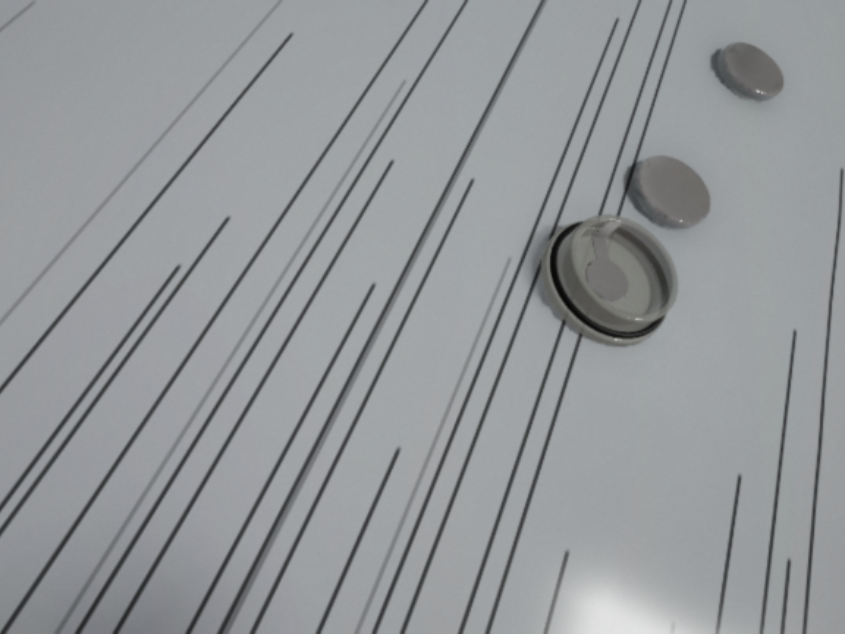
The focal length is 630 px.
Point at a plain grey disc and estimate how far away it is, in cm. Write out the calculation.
Pixel: (743, 71)
Edge pixels: (726, 46), (775, 96)
Apparent span = √((775 - 726)² + (96 - 46)²) = 70 px
Physical span ≈ 2.0 cm
Depth = focal length · physical span / apparent span = 630 · 2.0 / 70 = 18.0 cm
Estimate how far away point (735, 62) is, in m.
0.179
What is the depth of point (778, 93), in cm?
17.8
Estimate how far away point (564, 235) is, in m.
0.136
